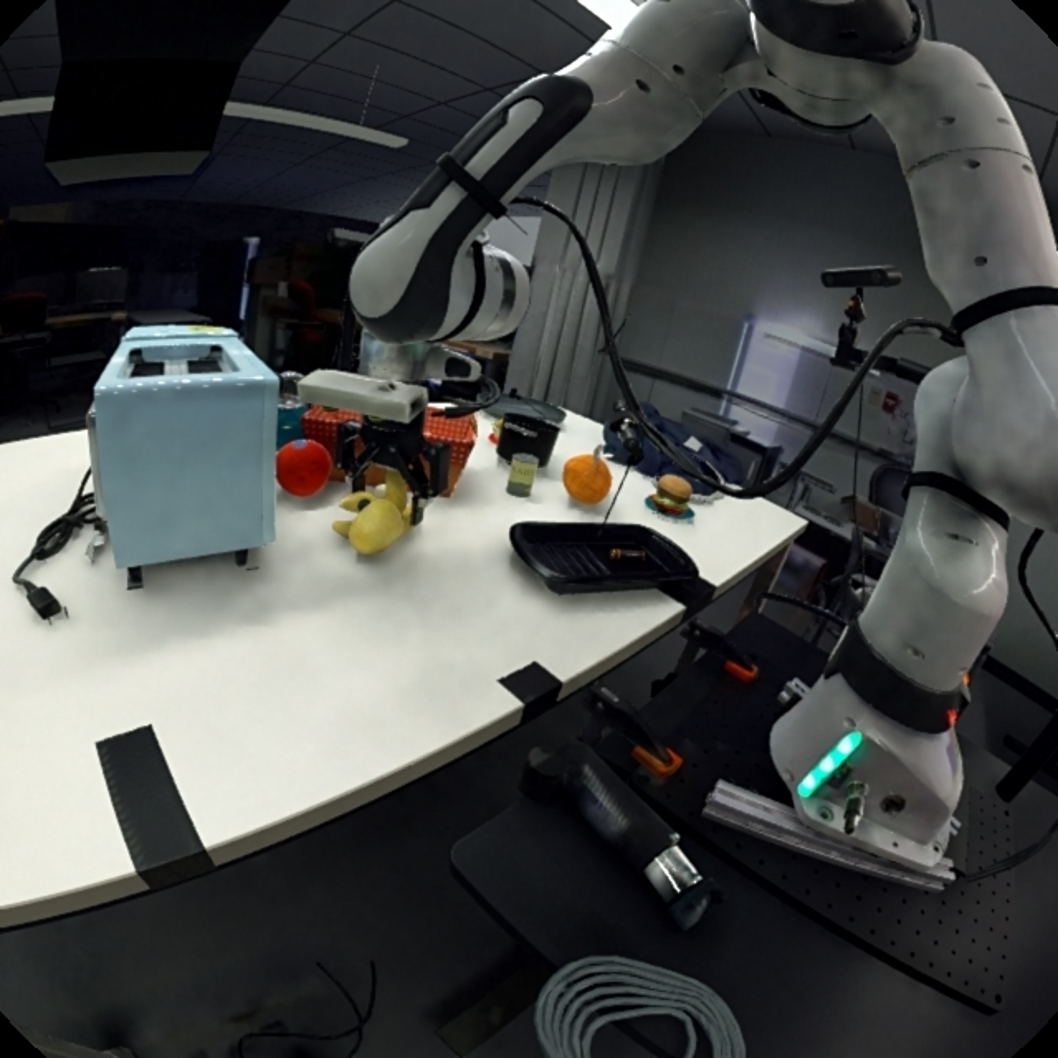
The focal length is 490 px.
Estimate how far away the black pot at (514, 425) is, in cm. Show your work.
Actual size ~ 10.5 cm
Edges: (499, 436), (553, 448)
Apparent size = sqrt((553 - 499)**2 + (448 - 436)**2) = 55 px
Distance = focal length * actual size / apparent size = 490 * 10.5 / 55 = 93.5 cm
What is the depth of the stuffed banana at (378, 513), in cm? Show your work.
Actual size ~ 9.2 cm
Edges: (345, 538), (406, 494)
Apparent size = sqrt((406 - 345)**2 + (538 - 494)**2) = 75 px
Distance = focal length * actual size / apparent size = 490 * 9.2 / 75 = 60.1 cm
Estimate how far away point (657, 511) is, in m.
0.882
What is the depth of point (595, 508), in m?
0.836
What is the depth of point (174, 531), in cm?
39.1
